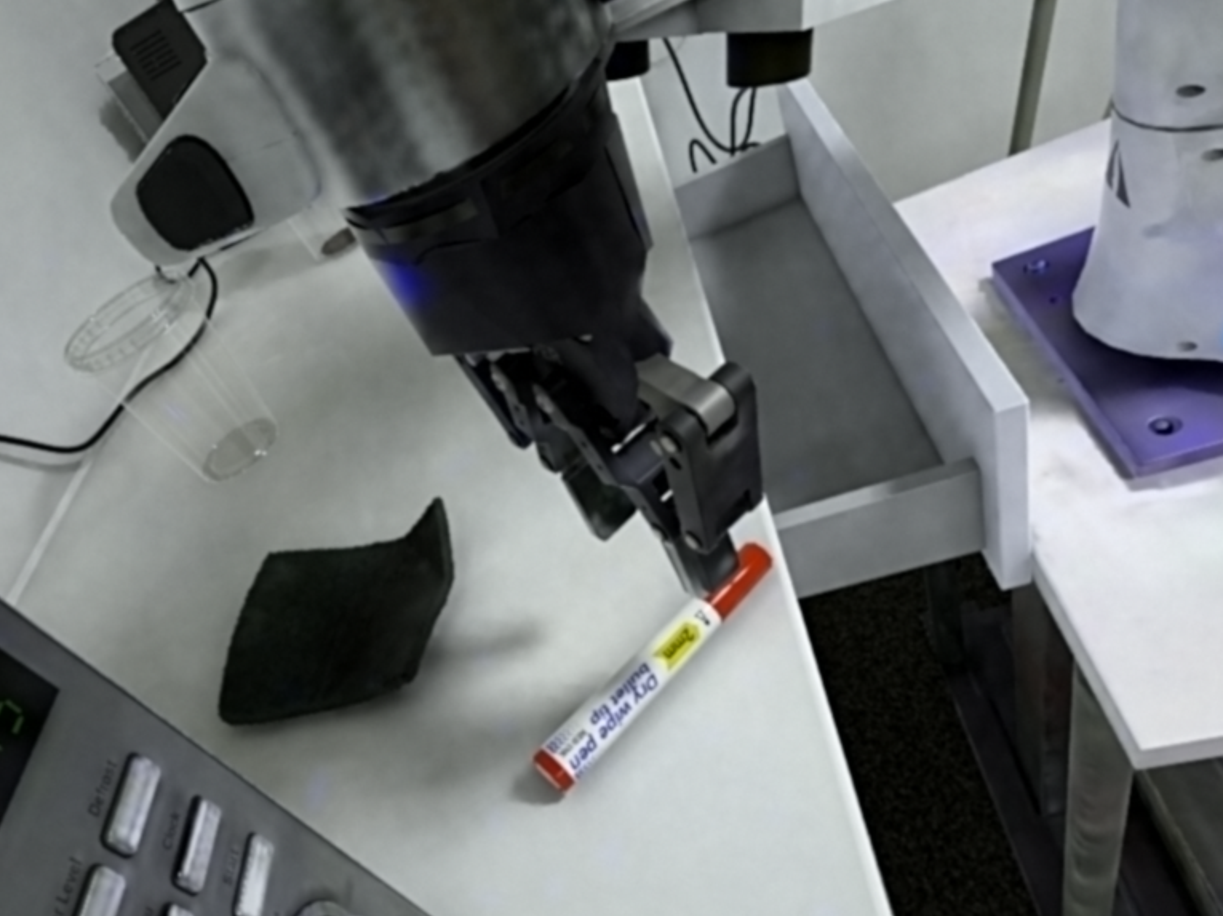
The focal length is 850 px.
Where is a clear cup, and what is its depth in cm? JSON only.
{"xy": [144, 363], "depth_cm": 57.4}
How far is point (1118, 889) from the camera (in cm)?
95.2
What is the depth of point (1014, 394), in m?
0.454
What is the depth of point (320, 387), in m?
0.690
